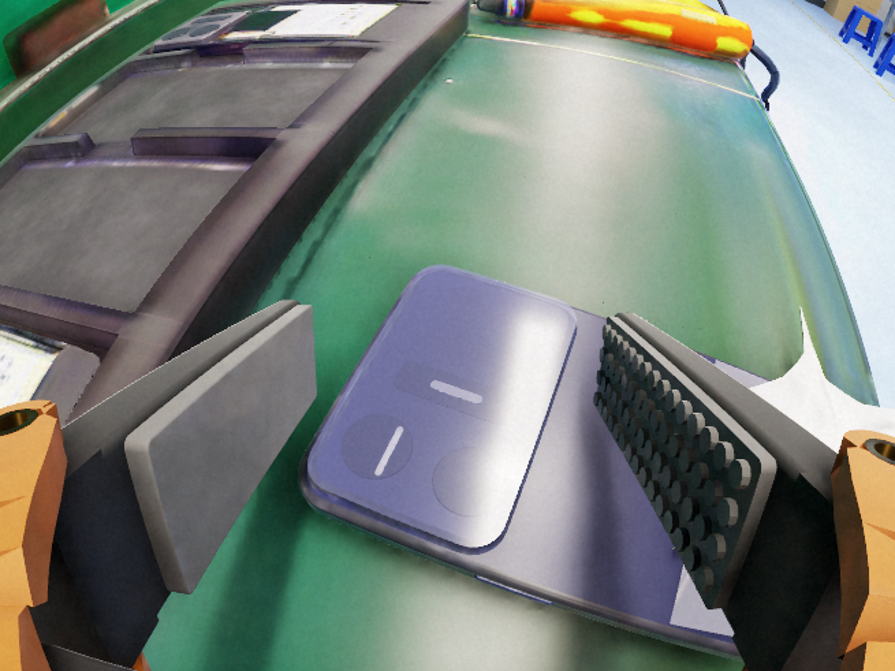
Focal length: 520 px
Verify: TCP axis passes within 40 mm of the surface at x=701, y=287. -> No.
Lateral shift needed to align the end effector with the electric screwdriver seen at x=733, y=38 in mm? -> 194 to the right
Tell me how far into the scene the electric screwdriver seen at x=733, y=38 sits, measured from the camera. (in mm) Digits only. -> 276
How much lateral travel brings the tool tip in line with the surface at x=216, y=328 in mm? -> 66 to the left
How far is it from the fingertips to the surface at x=155, y=321 in mm? Digits only. -> 78
How far in the gripper's pointing direction does the surface at x=216, y=328 lie beyond the fingertips in mm? Digits only. -> 21
